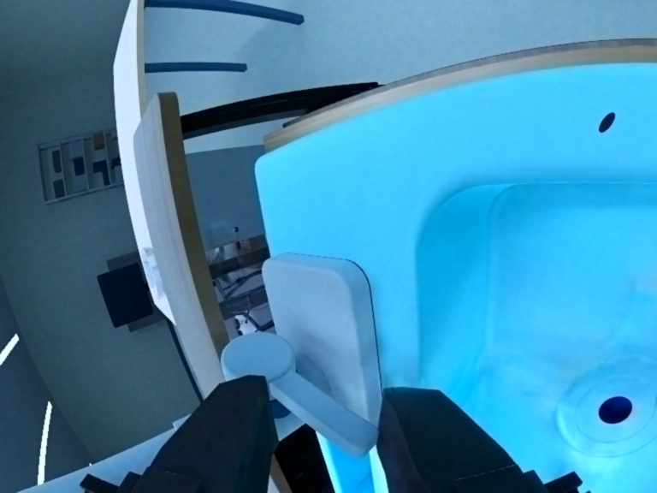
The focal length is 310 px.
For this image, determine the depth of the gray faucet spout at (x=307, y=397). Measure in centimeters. Approximately 8cm.
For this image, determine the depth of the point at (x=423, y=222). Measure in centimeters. Approximately 8cm.
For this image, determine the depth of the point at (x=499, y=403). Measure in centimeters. Approximately 13cm.
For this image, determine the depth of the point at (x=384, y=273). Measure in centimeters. Approximately 9cm.
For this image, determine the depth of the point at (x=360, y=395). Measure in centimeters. Approximately 10cm.
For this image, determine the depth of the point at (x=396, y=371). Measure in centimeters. Approximately 10cm.
